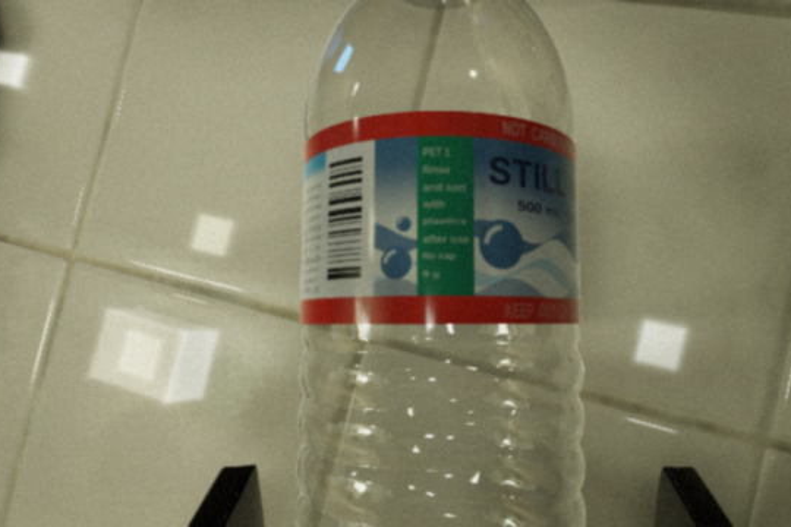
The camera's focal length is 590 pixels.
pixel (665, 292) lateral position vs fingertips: Right: 5.5cm
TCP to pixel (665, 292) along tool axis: 2.8cm
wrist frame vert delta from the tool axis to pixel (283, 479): Down: 3.0cm
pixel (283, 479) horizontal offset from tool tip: Left: 5.2cm
